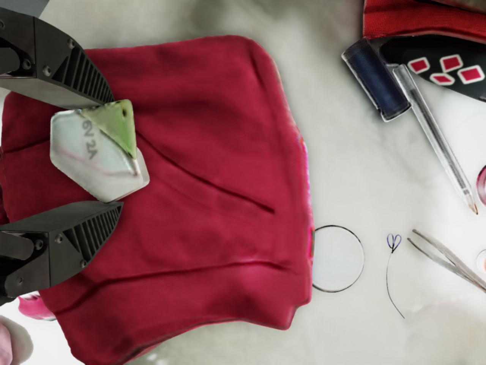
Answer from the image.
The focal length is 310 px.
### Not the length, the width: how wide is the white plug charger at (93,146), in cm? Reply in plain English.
Measured across, the white plug charger at (93,146) comes to 4.7cm.

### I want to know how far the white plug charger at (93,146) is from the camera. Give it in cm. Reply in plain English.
The camera sees the white plug charger at (93,146) at a depth of 16.6cm.

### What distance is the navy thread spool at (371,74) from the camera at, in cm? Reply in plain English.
The picture puts the navy thread spool at (371,74) at a depth of 22.0cm.

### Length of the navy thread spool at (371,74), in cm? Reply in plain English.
The real-world length of the navy thread spool at (371,74) comes to approximately 6.0cm.

